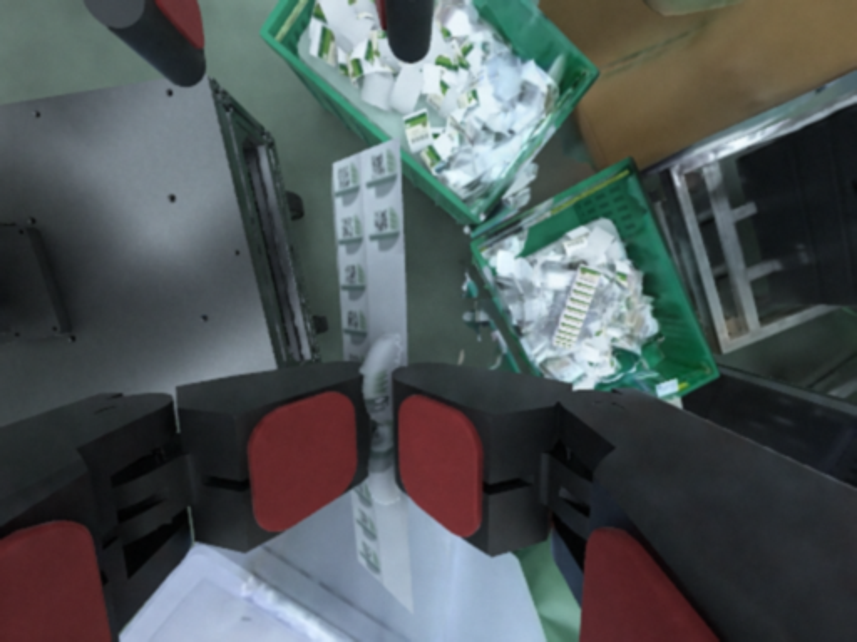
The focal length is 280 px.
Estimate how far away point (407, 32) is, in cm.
14.7
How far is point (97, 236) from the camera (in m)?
0.437
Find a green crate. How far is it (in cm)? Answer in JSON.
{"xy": [528, 17], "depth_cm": 56.6}
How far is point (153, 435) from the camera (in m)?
0.065
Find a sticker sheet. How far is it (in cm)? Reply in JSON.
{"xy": [374, 244], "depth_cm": 10.8}
